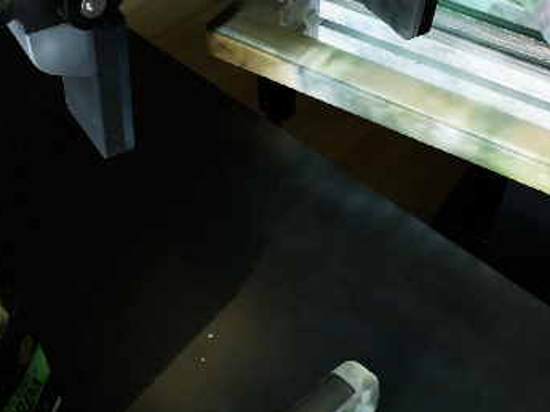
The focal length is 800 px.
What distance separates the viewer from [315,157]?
0.63 m

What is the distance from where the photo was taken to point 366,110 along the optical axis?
62.0cm

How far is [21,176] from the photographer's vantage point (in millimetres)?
621

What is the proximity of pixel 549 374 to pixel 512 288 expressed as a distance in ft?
0.22

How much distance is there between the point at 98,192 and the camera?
1.998ft

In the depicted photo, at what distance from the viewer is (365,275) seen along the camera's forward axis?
55.4cm

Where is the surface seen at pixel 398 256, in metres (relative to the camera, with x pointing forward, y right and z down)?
(0.565, 0.087, 0.036)

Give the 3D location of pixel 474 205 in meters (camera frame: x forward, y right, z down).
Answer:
(1.310, 0.323, 0.000)

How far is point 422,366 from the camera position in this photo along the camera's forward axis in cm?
50.5

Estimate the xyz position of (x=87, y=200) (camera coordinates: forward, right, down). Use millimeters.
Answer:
(603, -141, -4)

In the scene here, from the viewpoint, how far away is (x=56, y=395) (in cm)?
47.7

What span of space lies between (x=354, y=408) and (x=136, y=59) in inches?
15.53

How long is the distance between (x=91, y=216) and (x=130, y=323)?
0.337 feet

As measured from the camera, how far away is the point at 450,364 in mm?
505

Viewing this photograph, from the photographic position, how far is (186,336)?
52.1cm

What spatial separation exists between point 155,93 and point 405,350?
31.5 centimetres
